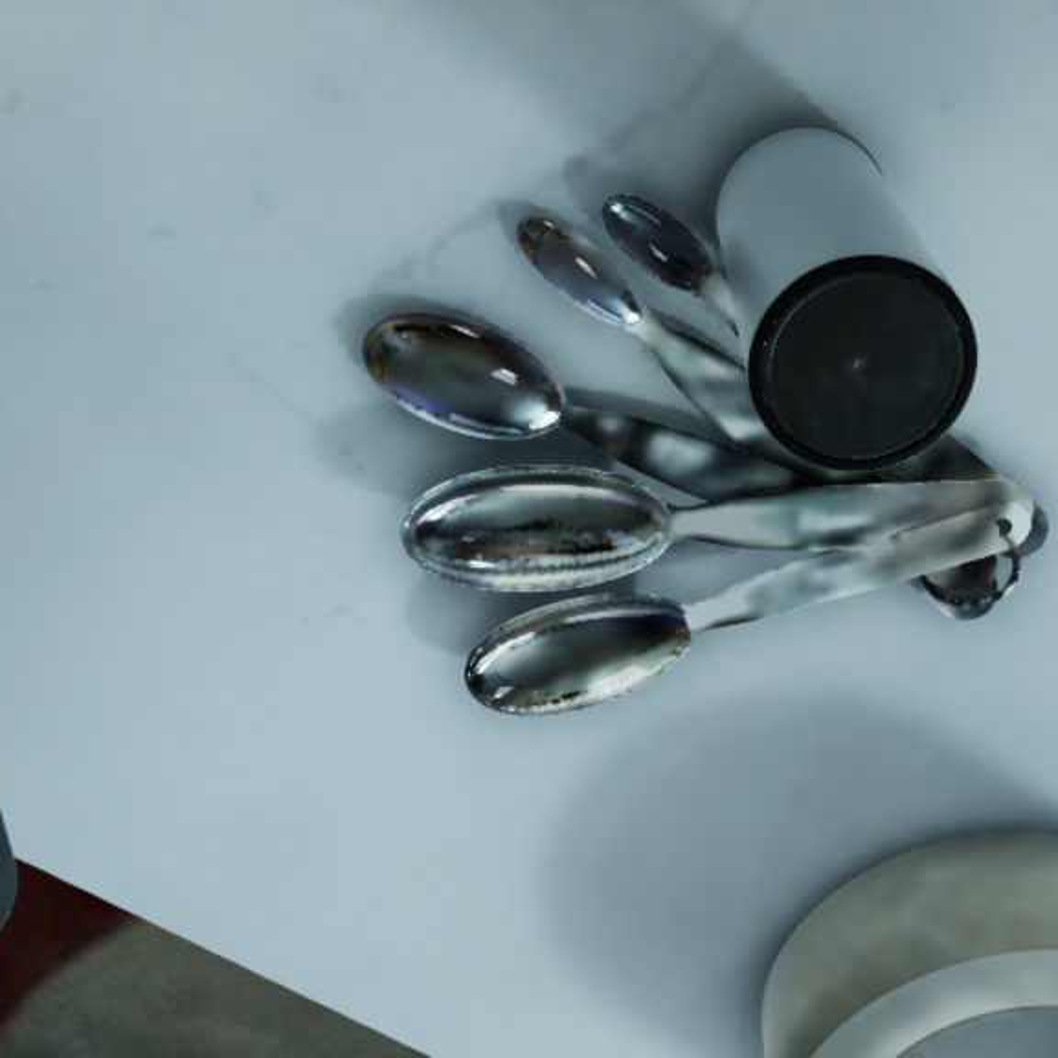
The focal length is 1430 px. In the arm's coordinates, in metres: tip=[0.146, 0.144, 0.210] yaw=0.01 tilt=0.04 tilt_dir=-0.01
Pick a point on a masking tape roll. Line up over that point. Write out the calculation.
Masking tape roll: pixel (834, 972)
Where the gripper would land: (638, 63)
Offset right in the image ≈ 0.042 m
Offset up in the image ≈ -0.196 m
Image right, in the arm's axes = (cos(yaw), sin(yaw)) = (cos(0.01), sin(0.01)) = (1.000, 0.010)
Image up, in the arm's axes = (-sin(yaw), cos(yaw)) = (-0.010, 1.000)
Move = offset right · image right + offset up · image up = 0.042 · (1.000, 0.010) + (-0.196) · (-0.010, 1.000) = (0.044, -0.196) m
New position = tip + move = (0.146, 0.144) + (0.044, -0.196) = (0.190, -0.052) m
Length of the move = √(0.044² + (-0.196)²) = 0.201 m
Lined up before the move (within 0.02 m)? 0.201 ≥ 0.02, so no
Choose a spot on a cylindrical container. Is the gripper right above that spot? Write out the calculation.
Cylindrical container: pixel (897, 342)
Where the gripper would land: (638, 63)
Offset right in the image ≈ 0.034 m
Offset up in the image ≈ -0.022 m
Image right, in the arm's axes = (cos(yaw), sin(yaw)) = (cos(0.01), sin(0.01)) = (1.000, 0.010)
Image up, in the arm's axes = (-sin(yaw), cos(yaw)) = (-0.010, 1.000)
Move = offset right · image right + offset up · image up = 0.034 · (1.000, 0.010) + (-0.022) · (-0.010, 1.000) = (0.034, -0.022) m
New position = tip + move = (0.146, 0.144) + (0.034, -0.022) = (0.180, 0.122) m
Length of the move = √(0.034² + (-0.022)²) = 0.040 m
Lined up (within 0.02 m)? 0.040 ≥ 0.02, so no
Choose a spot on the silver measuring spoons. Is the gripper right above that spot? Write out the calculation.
Silver measuring spoons: pixel (456, 366)
Where the gripper would land: (638, 63)
Offset right in the image ≈ -0.036 m
Offset up in the image ≈ -0.054 m
Image right, in the arm's axes = (cos(yaw), sin(yaw)) = (cos(0.01), sin(0.01)) = (1.000, 0.010)
Image up, in the arm's axes = (-sin(yaw), cos(yaw)) = (-0.010, 1.000)
Move = offset right · image right + offset up · image up = -0.036 · (1.000, 0.010) + (-0.054) · (-0.010, 1.000) = (-0.035, -0.054) m
New position = tip + move = (0.146, 0.144) + (-0.035, -0.054) = (0.111, 0.090) m
Length of the move = √((-0.035)² + (-0.054)²) = 0.064 m
Lined up (within 0.02 m)? 0.064 ≥ 0.02, so no
